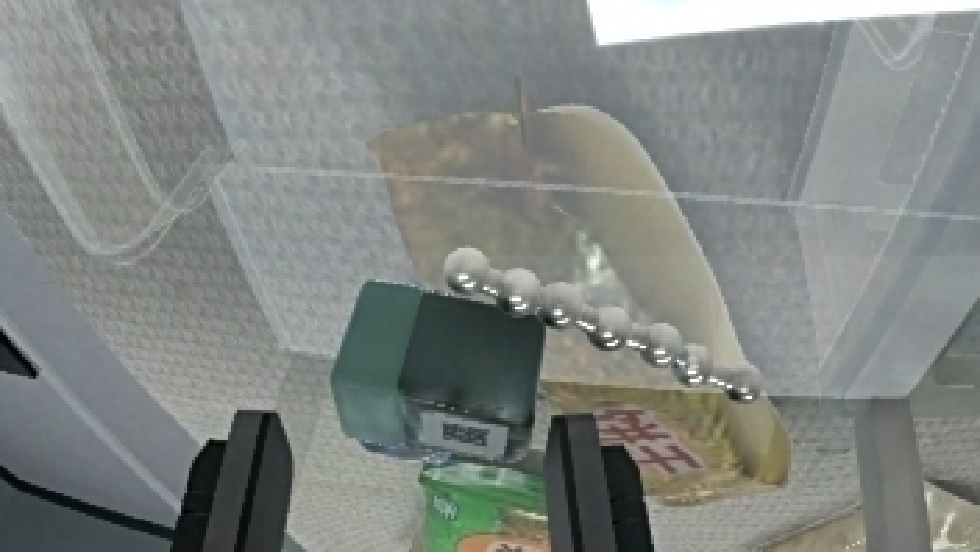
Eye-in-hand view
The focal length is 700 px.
Q: Is the steel beads found on the right side of the jaws from the camera's view?
A: Yep
Q: Quick one: fingertip distance to the teal box at [407, 394]?
A: 0.5 inches
Q: How far would my fingertips travel in a straight line to get to the surface at [416, 322]?
A: 1.0 inches
Q: How far in front of the tool tip does the steel beads sit along the gripper's pointing direction, ignoring sideways offset?
A: 0.7 inches
